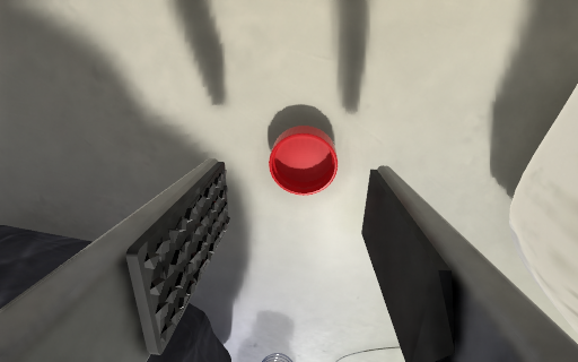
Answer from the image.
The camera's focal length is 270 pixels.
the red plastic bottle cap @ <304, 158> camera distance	12.7 centimeters
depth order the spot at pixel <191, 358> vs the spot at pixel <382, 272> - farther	The spot at pixel <191, 358>
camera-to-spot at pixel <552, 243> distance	8.5 centimeters
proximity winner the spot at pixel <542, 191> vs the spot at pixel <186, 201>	The spot at pixel <186, 201>
